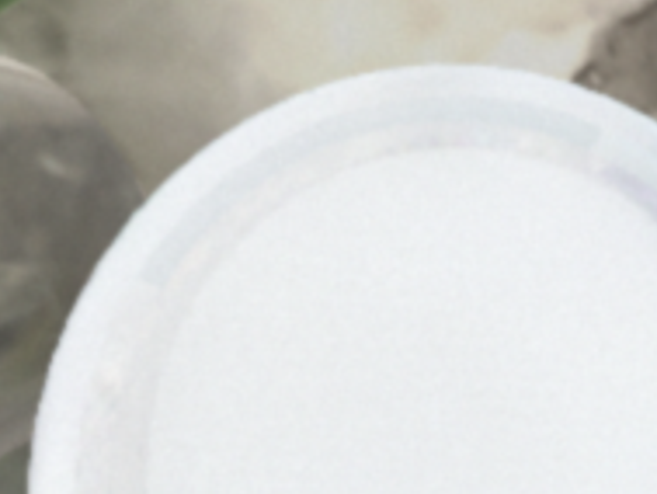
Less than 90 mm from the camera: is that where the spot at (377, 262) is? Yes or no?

no

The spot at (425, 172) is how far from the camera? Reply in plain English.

About 173 mm.

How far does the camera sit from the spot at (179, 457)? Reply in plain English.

It's about 160 mm away.

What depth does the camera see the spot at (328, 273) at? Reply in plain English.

About 168 mm from the camera.

